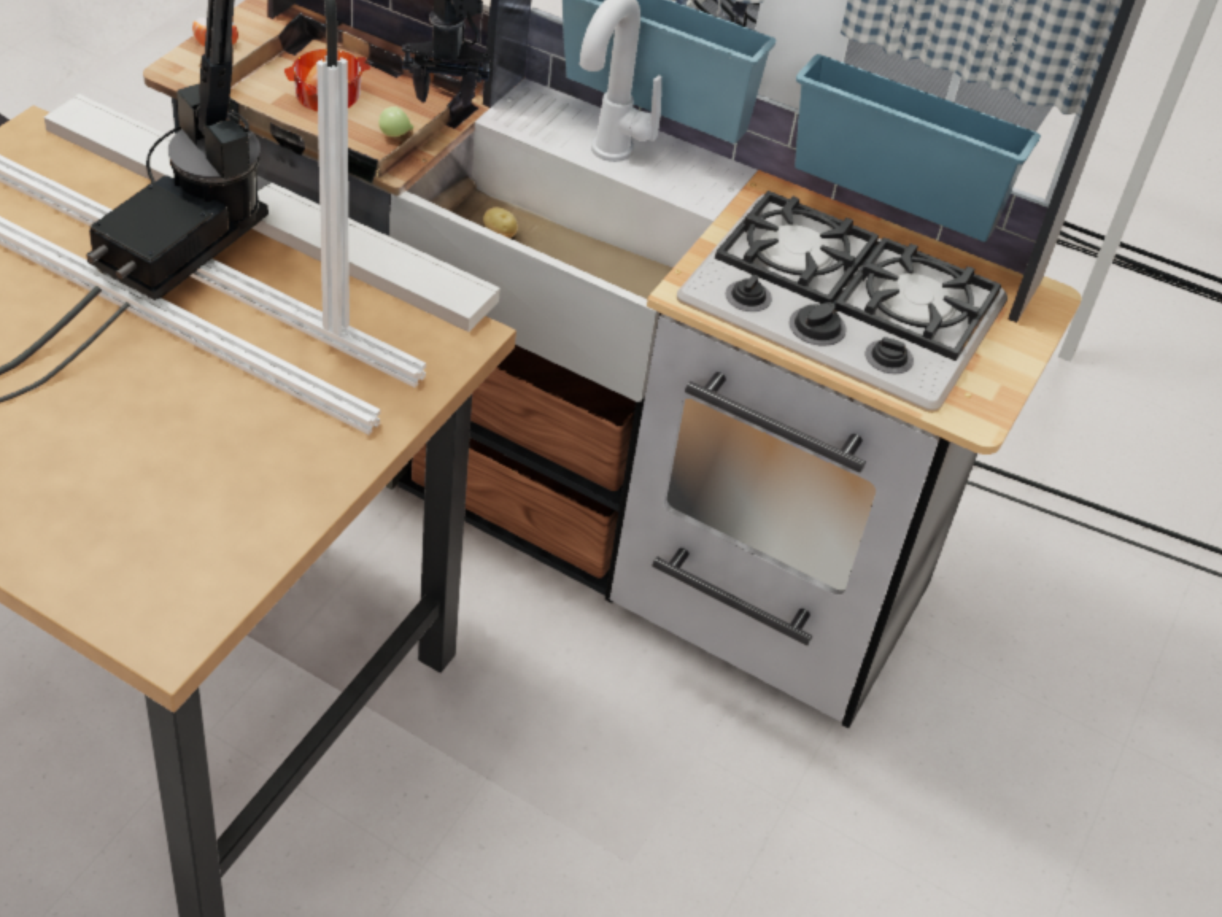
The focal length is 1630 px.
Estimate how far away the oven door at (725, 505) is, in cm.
181.6
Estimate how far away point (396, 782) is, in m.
1.89
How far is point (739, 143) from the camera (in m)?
1.91
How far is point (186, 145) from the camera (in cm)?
174.3
